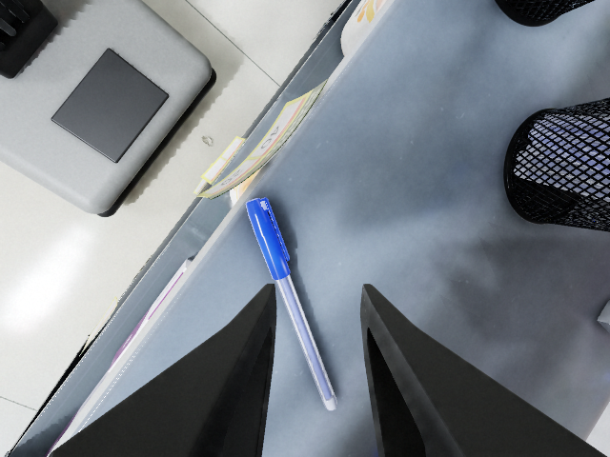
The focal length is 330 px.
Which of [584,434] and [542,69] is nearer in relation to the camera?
[542,69]

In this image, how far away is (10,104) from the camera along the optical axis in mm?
681

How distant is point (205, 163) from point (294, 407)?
2.971 ft

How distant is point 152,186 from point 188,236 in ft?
1.716

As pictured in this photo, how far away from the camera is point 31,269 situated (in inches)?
35.57

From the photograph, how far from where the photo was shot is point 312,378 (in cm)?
20.7

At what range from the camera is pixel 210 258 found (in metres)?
0.177

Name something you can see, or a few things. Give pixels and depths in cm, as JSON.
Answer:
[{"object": "blue pen", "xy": [327, 396], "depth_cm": 20.1}, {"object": "black mesh holder", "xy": [526, 208], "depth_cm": 22.8}, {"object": "price tag", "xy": [285, 131], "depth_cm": 20.9}]

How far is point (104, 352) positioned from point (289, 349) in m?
0.458

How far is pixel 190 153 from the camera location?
987 millimetres

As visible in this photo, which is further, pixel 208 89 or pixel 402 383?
pixel 208 89

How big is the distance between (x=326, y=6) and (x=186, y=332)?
3.828 feet

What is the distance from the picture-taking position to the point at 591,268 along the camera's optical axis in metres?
0.274

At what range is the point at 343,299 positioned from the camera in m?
0.206

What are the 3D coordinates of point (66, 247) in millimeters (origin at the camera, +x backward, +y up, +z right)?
(-921, -52, -664)

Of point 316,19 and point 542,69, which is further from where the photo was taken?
point 316,19

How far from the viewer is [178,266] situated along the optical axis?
1.756ft

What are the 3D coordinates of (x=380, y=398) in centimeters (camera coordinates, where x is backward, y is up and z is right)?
(-9.3, -4.8, 2.1)
